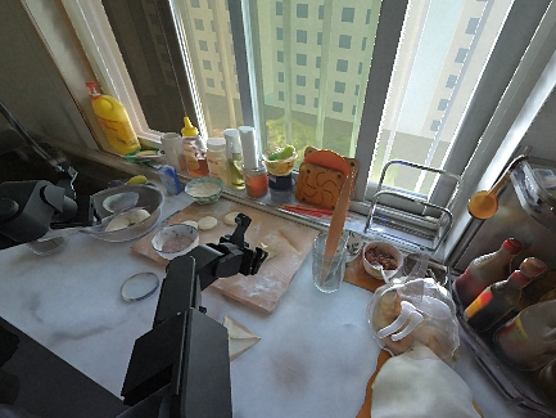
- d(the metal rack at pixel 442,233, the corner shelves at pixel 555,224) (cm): 32.9
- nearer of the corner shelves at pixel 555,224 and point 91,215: corner shelves at pixel 555,224
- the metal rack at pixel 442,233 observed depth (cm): 62.7
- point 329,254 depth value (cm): 59.0
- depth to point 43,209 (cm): 54.8
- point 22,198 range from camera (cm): 52.3
